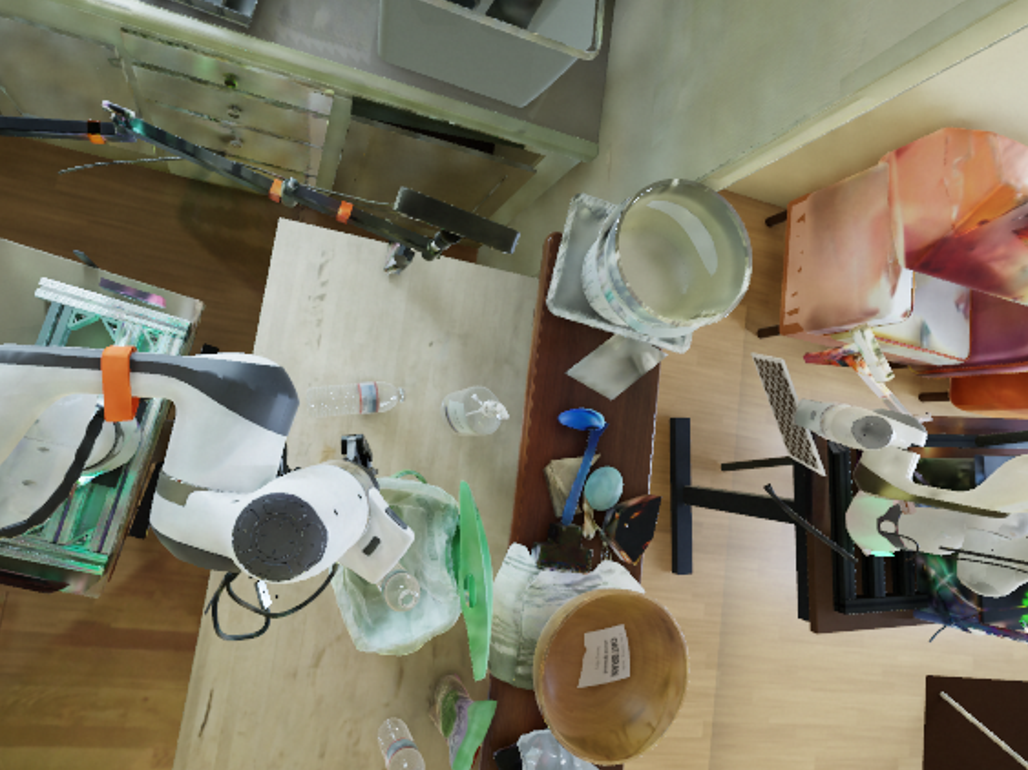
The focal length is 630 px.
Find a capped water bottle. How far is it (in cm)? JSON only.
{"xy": [393, 739], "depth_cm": 113.1}
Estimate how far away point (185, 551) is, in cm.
52.8
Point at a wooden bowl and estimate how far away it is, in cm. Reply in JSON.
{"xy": [596, 703], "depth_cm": 114.0}
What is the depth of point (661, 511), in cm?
245.4
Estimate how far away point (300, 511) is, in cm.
48.6
